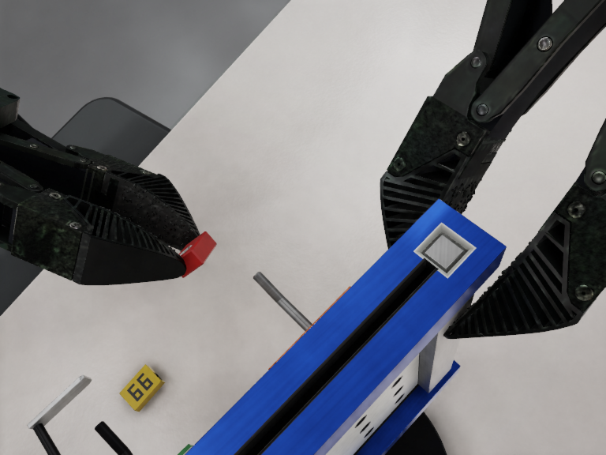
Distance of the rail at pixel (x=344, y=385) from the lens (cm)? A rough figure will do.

15 cm

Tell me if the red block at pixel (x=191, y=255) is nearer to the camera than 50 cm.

yes

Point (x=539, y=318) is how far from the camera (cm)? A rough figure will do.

17 cm

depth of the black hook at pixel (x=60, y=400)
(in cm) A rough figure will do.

22 cm

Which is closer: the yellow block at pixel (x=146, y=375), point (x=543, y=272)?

point (x=543, y=272)

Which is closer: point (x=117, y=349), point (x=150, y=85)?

point (x=117, y=349)

